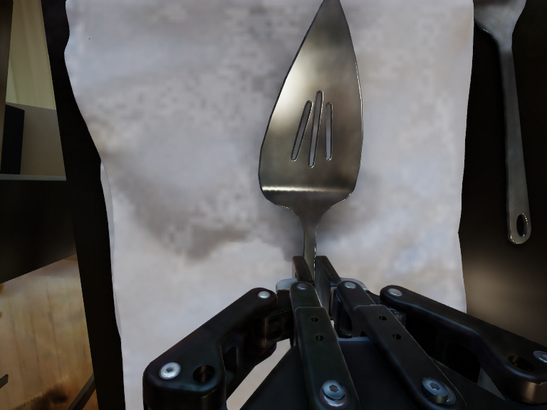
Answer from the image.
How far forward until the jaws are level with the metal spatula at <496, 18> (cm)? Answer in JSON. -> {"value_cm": 5.5}
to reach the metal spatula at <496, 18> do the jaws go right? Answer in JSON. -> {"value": true}
